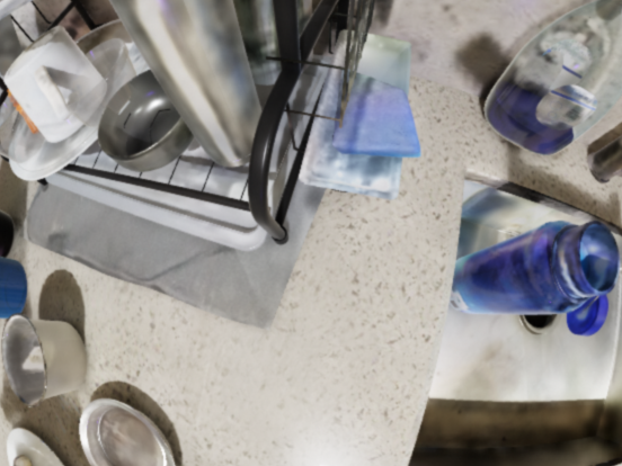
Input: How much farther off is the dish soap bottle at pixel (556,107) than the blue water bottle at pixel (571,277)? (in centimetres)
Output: ~4.9 centimetres
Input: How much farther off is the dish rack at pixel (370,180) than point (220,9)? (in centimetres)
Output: ~12.3 centimetres
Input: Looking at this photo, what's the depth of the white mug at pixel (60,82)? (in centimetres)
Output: ~20.1 centimetres
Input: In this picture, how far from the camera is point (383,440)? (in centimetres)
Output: ~24.7 centimetres
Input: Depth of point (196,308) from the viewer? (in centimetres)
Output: ~29.0 centimetres
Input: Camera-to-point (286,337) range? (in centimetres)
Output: ~27.9 centimetres
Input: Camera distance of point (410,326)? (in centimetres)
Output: ~27.5 centimetres
